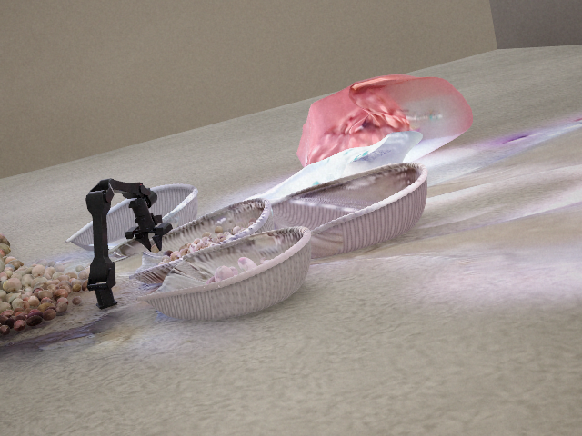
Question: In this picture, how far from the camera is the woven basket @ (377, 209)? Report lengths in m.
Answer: Around 3.47 metres.

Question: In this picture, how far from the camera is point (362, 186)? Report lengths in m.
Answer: Around 3.87 metres.

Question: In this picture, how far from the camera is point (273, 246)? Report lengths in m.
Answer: Around 3.37 metres.

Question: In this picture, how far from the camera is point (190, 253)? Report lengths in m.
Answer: Around 3.49 metres.

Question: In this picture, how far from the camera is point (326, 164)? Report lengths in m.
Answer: Around 4.39 metres.

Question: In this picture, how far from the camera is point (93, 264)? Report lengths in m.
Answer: Around 3.44 metres.

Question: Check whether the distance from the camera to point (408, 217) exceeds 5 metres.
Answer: No.

